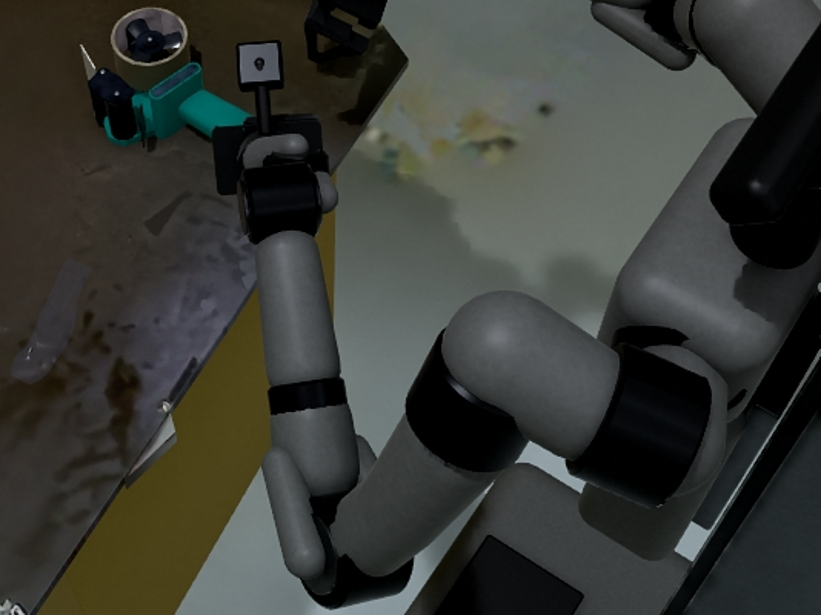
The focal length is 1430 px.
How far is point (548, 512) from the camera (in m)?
1.952
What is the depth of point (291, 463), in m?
1.129
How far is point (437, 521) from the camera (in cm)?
101.0
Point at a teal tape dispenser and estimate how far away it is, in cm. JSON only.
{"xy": [134, 106], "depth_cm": 160.1}
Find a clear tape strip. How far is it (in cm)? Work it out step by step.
Pixel: (51, 348)
Edge pixels: (38, 315), (72, 332)
Size in the image = √((72 - 38)² + (332 - 315)²) = 38 px
Physical size ≈ 4.0 cm
Distance = focal length × physical size / size in the image = 1430 × 4.0 / 38 = 150.5 cm
